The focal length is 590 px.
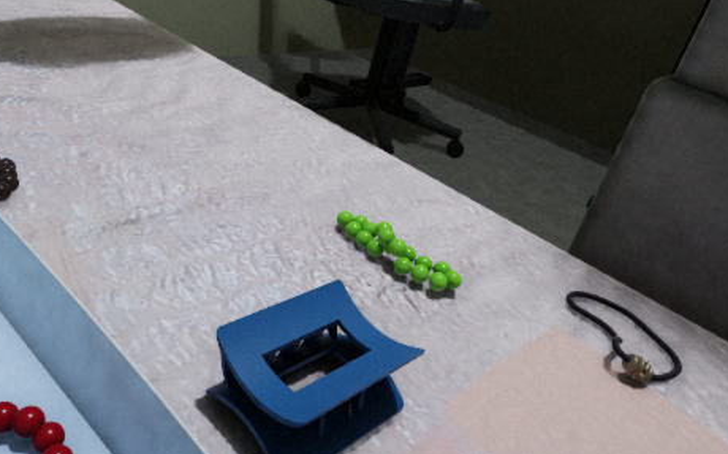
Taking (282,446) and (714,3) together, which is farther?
(714,3)

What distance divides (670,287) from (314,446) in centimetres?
31.7

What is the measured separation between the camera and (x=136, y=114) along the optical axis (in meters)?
0.412

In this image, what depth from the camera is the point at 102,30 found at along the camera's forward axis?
568mm

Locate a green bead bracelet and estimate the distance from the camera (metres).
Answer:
[394, 245], 0.325 metres

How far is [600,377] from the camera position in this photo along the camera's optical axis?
11.86 inches

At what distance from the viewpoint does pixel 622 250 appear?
1.462ft

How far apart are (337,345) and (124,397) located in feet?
0.306

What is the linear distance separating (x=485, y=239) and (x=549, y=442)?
0.517ft

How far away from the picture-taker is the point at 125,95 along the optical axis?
44.0cm

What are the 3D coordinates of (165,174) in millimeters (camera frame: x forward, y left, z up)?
(356, 124, 33)

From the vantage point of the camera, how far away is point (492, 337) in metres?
0.307

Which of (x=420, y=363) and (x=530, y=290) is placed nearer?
(x=420, y=363)

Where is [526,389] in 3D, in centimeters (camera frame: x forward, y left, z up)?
(28.0, -7.1, -7.1)

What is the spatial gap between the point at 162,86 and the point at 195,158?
5.27 inches

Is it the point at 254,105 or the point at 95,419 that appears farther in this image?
the point at 254,105

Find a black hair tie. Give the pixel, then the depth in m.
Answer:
[635, 364], 0.297 m

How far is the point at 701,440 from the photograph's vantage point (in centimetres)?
28.2

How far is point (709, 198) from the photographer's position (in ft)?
1.324
